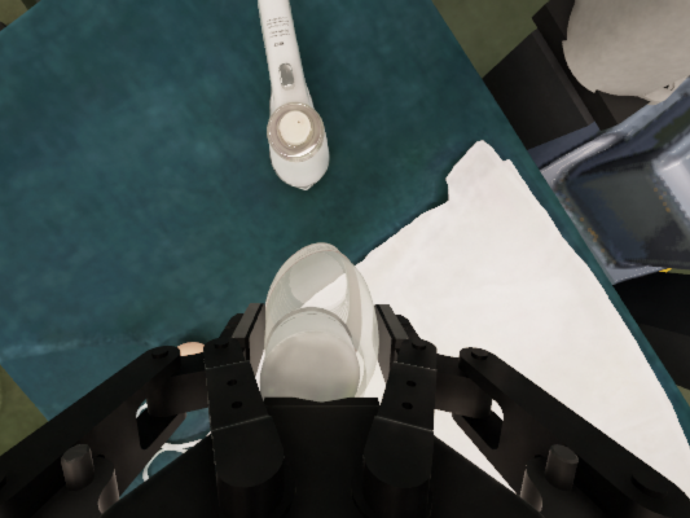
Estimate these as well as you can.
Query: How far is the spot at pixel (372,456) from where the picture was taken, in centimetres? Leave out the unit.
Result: 6
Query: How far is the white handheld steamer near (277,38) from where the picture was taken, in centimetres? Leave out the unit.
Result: 31
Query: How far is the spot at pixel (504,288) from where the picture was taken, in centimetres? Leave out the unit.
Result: 45
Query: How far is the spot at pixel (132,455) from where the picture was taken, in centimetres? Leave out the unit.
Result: 8
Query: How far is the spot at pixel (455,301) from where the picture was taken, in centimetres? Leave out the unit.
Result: 44
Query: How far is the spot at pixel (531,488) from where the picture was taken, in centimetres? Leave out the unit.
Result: 7
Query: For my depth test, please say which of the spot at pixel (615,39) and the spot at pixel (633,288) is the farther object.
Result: spot at pixel (633,288)
